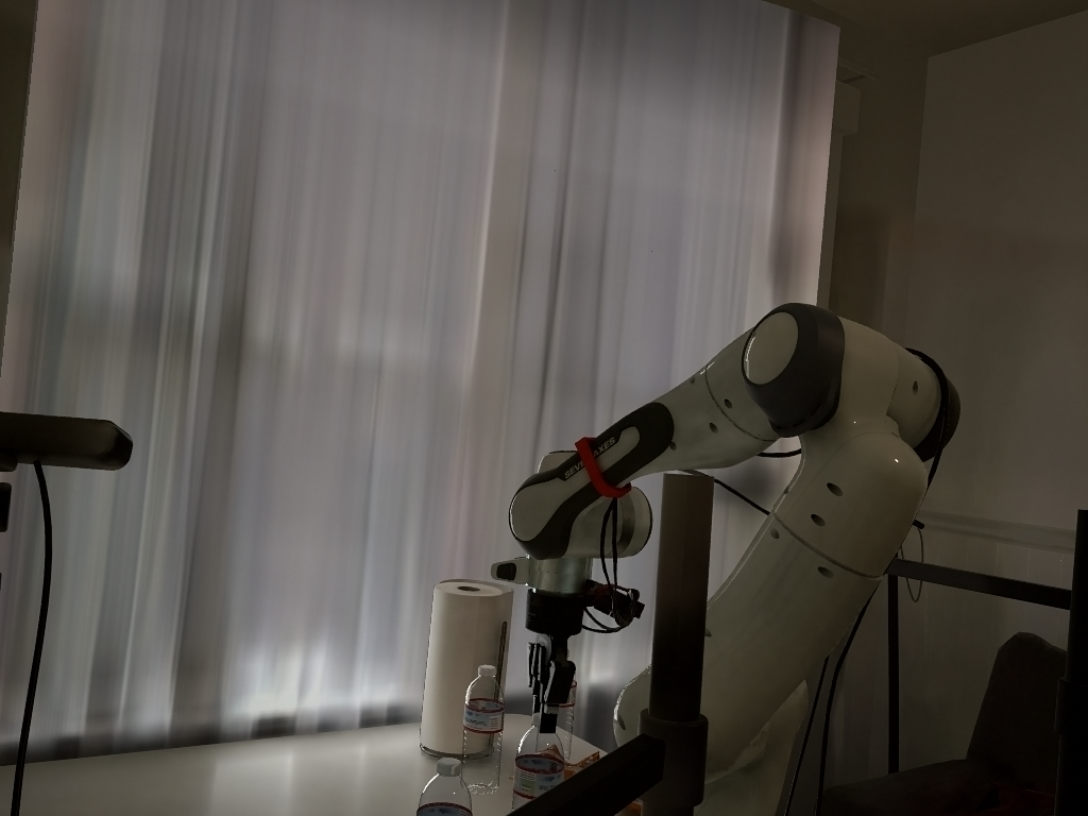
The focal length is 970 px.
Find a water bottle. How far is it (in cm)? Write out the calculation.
Position in the image: (486, 763)
Edges: (479, 794), (486, 676)
Apparent size = sqrt((486 - 479)**2 + (794 - 676)**2) = 118 px
True size ~ 18.0 cm
Distance = focal length * true size / apparent size = 970 * 18.0 / 118 = 148.0 cm
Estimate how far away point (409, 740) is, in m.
1.759
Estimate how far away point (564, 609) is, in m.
1.226
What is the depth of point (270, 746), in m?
1.662
